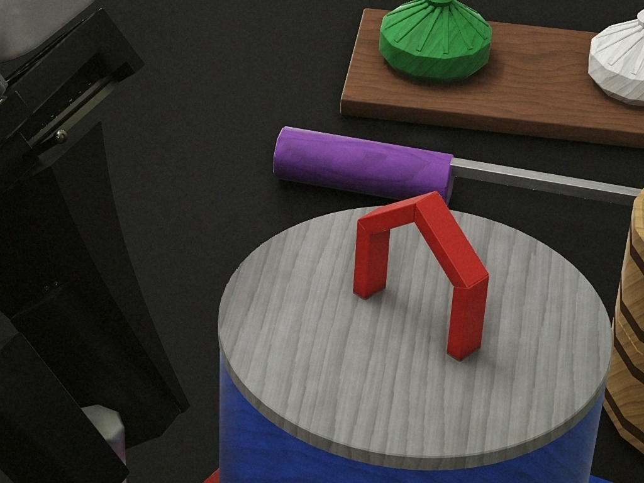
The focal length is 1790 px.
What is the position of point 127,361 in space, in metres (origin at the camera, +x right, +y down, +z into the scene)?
(-0.048, 0.030, 0.441)

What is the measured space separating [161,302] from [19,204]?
0.587ft

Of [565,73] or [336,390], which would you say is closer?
[336,390]

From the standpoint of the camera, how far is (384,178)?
646mm

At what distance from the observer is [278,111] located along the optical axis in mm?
703

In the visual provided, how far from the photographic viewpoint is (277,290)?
0.396 metres

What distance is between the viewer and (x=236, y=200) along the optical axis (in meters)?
0.654

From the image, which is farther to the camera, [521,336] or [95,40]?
[95,40]

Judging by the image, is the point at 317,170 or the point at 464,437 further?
the point at 317,170

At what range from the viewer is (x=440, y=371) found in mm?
376

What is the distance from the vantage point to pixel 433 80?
0.705 m

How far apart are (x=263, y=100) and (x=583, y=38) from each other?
0.455 ft

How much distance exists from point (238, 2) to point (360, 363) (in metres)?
0.416

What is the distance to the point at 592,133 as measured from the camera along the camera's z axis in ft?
2.261

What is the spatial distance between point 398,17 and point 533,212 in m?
0.107

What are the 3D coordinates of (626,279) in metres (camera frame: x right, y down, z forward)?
(0.091, 0.011, 0.532)

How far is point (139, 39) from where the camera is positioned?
74.3cm
